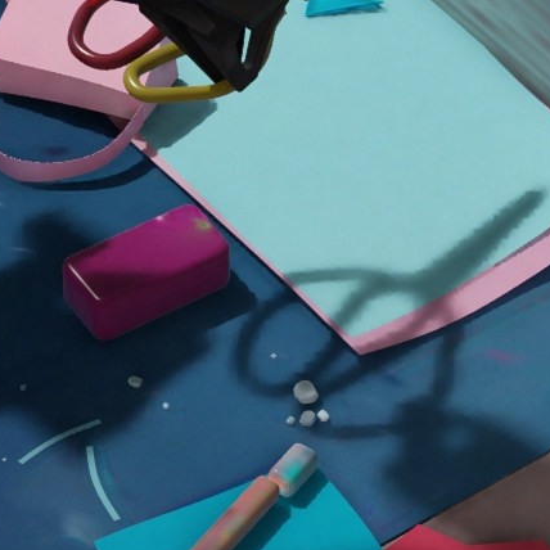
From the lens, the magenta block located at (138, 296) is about 1.5 metres away.
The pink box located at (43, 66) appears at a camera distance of 1.6 metres.
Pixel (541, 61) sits 1.6 metres from the camera.
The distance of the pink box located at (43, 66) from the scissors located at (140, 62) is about 0.2 metres.
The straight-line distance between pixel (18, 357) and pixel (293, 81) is 0.3 metres.
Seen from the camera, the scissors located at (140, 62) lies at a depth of 1.4 metres.
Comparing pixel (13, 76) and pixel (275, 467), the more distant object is pixel (13, 76).
